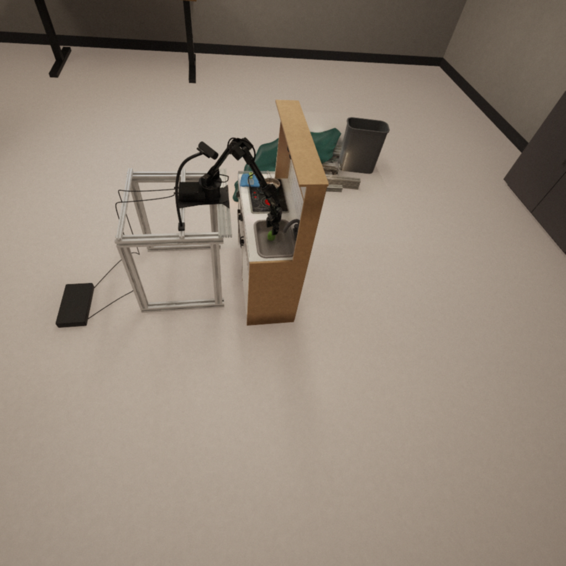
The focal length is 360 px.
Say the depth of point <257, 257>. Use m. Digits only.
1.60
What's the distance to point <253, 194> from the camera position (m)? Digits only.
1.85
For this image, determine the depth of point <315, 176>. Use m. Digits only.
1.31
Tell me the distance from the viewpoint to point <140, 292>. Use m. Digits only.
1.82
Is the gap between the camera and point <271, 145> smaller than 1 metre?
Nope
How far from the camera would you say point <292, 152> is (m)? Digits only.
1.39
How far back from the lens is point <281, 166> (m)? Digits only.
1.91
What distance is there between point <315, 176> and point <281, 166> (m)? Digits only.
0.65
